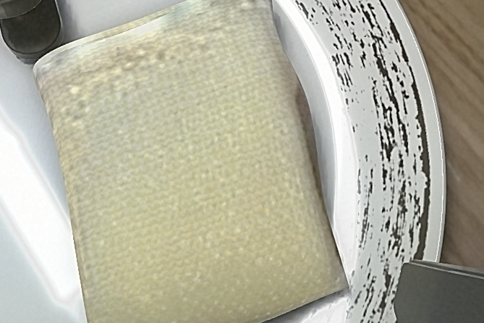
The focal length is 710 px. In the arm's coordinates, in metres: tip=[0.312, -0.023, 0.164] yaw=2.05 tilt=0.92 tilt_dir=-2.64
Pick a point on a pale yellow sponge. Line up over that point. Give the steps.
Pale yellow sponge: at (188, 120)
Going straight down, the gripper lands at: (193, 309)
Gap right in the image: about -0.001 m
Gap up in the image: about 0.054 m
Image right, in the arm's axes = (cos(yaw), sin(yaw)) = (cos(2.05), sin(2.05)) = (-0.461, 0.887)
Image up, in the arm's axes = (-sin(yaw), cos(yaw)) = (-0.887, -0.461)
Move = gap right * image right + gap up * image up = -0.001 * (-0.461, 0.887) + 0.054 * (-0.887, -0.461) = (-0.047, -0.026) m
Target = tip + move = (0.312, -0.023) + (-0.047, -0.026) = (0.265, -0.049) m
Length of the move = sqrt((-0.047)^2 + (-0.026)^2) = 0.054 m
Lined up before the move (within 0.02 m)? 0.054 >= 0.02, so no
